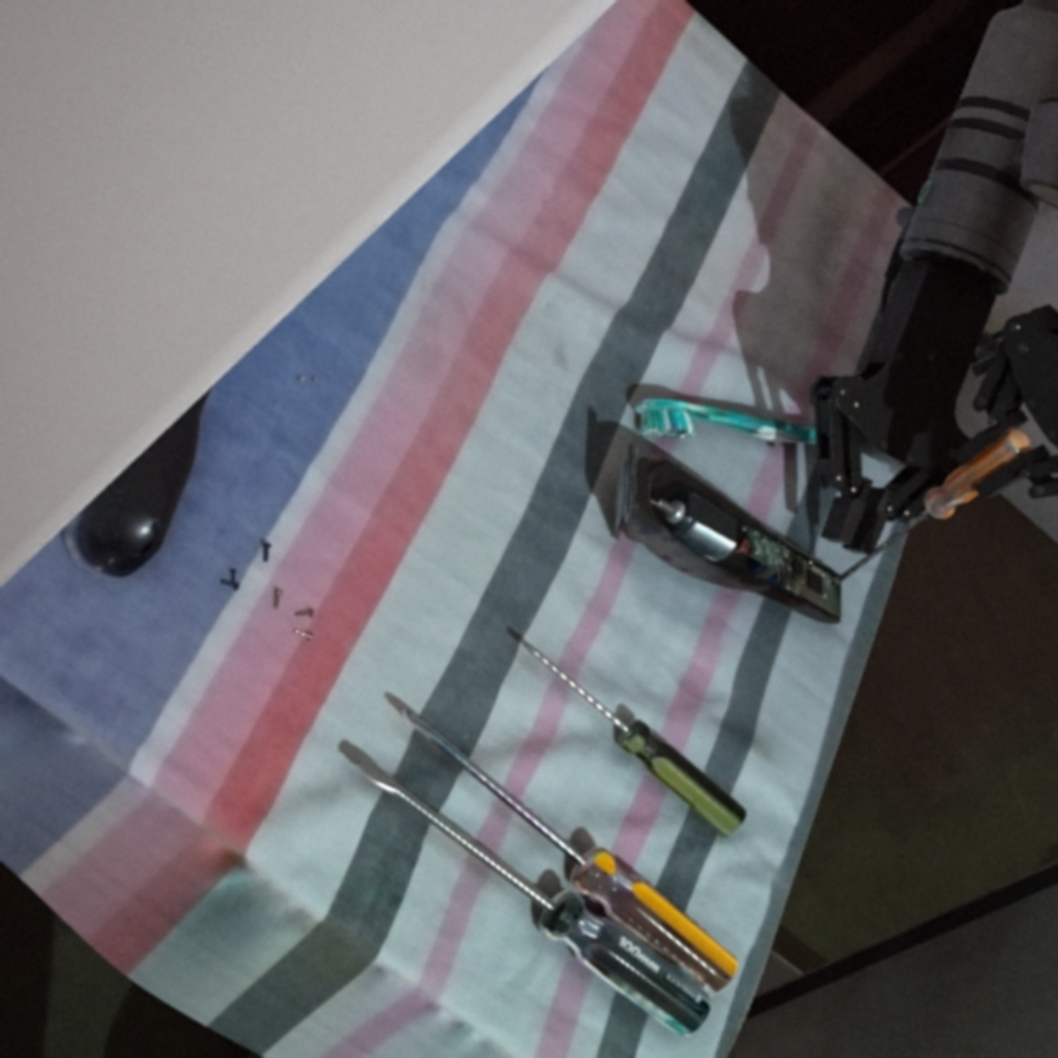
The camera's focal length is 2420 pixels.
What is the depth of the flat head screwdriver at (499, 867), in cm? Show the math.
Real size ≈ 18.2 cm
Endpoints: (359, 761), (703, 1022)
Size in the image = √((703 − 359)² + (1022 − 761)²) = 432 px
Distance from the camera = focal length × real size ÷ size in the image = 2420 × 18.2 ÷ 432 = 102.0 cm
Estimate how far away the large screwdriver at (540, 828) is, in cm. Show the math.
Real size ≈ 18.0 cm
Endpoints: (403, 714), (728, 983)
Size in the image = √((728 − 403)² + (983 − 714)²) = 422 px
Distance from the camera = focal length × real size ÷ size in the image = 2420 × 18.0 ÷ 422 = 103.2 cm
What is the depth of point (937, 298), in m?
1.17
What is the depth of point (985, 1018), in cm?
129.9
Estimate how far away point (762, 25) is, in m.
2.17
